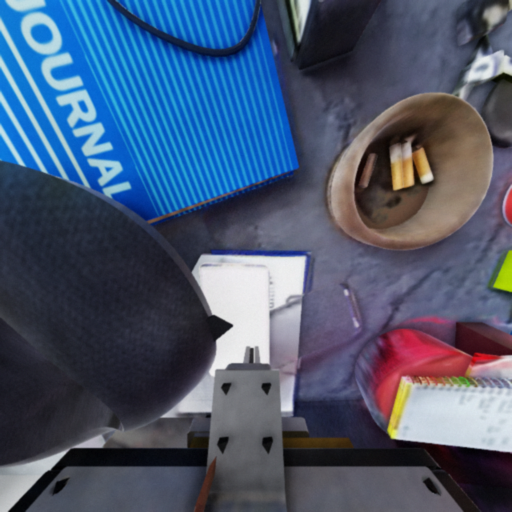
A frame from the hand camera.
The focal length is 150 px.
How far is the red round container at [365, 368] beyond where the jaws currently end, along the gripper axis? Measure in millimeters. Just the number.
30
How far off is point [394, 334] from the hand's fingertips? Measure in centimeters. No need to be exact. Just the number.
18
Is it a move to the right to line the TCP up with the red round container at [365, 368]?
yes
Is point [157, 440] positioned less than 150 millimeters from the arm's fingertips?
no
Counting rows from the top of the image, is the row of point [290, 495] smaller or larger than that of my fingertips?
larger
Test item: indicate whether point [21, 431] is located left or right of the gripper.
left
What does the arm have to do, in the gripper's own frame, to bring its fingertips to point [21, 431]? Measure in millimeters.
272 to the left, 106 down, 17 forward
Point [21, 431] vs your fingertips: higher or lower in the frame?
lower
